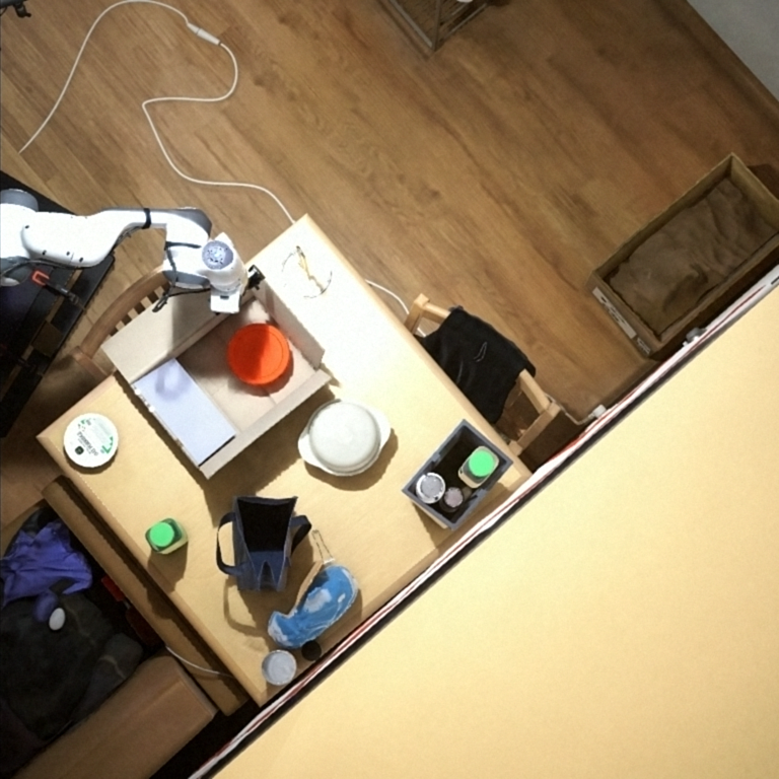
[request] In this image, is the snack jar at pixel (276, 667) narrower than 0.2 m? Answer yes or no.
[reply] yes
[request] Width of the orange round disc greater than 0.1 m? Answer yes or no.
[reply] yes
[request] Planning a pinch grasp on the white lidded dish: how wide is it? (in m)
[reply] 0.19
[request] Compute the norm of the vector from the orange round disc at pixel (250, 345) to the snack jar at pixel (276, 667). (in m)
[reply] 0.81
